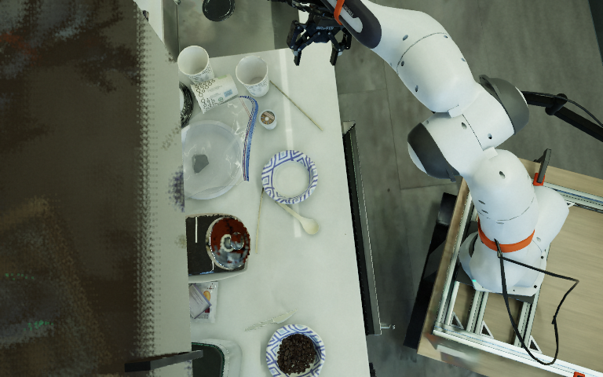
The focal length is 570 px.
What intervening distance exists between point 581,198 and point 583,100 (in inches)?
41.01

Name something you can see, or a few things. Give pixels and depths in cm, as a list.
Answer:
- paper cup [252, 67]: 159.9 cm
- blue white paper bowl [296, 182]: 157.1 cm
- silver jar lid [228, 242]: 138.4 cm
- snack packet [211, 297]: 151.8 cm
- clear zip plastic bag [234, 130]: 152.4 cm

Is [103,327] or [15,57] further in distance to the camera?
[103,327]

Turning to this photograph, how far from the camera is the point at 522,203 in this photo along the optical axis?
1.006 meters

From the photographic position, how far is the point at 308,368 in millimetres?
1459

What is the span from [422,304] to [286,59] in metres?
1.077

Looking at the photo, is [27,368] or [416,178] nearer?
[27,368]

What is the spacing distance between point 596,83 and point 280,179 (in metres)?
1.628

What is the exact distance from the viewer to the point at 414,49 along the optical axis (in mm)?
962

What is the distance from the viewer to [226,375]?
1304 mm

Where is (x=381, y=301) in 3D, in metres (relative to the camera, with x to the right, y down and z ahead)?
(0.328, 0.462, 2.317)

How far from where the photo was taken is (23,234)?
47.0 cm

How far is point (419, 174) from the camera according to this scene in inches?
95.21

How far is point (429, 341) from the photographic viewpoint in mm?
1539

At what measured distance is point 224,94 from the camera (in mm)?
1595

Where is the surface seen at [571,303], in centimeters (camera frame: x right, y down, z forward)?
(72.5, 30.9, 152.6)

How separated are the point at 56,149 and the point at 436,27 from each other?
0.681 m

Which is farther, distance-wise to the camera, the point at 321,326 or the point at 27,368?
the point at 321,326
